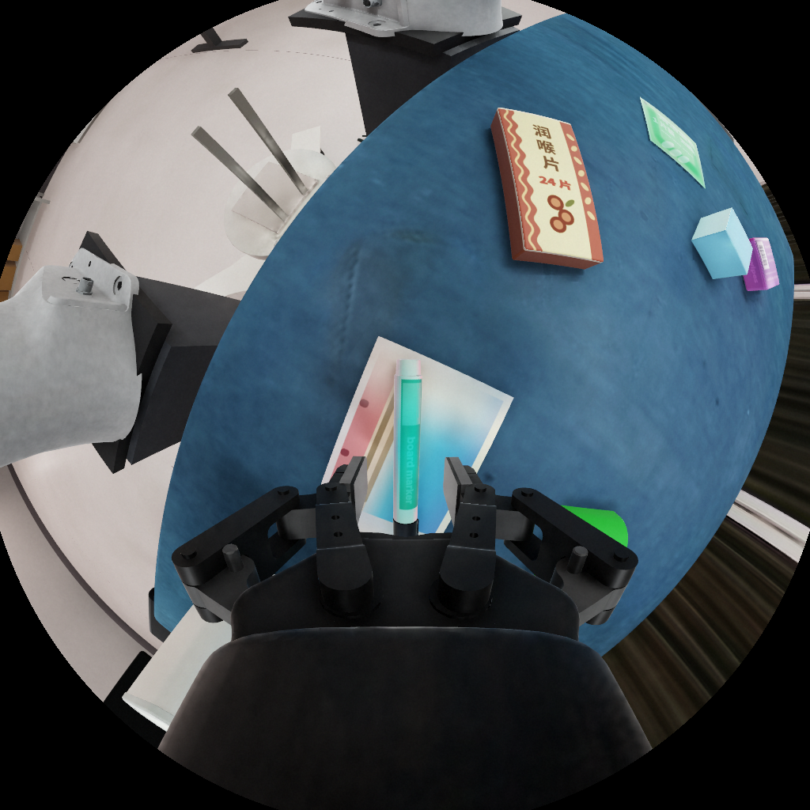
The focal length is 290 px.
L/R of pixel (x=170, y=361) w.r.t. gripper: left
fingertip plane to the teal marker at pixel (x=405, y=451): 0.019 m
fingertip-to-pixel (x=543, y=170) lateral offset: right by 0.087 m
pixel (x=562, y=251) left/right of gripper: right
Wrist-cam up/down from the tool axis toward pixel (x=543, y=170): up
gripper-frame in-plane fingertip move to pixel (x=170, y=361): left by 0.195 m and up by 0.067 m
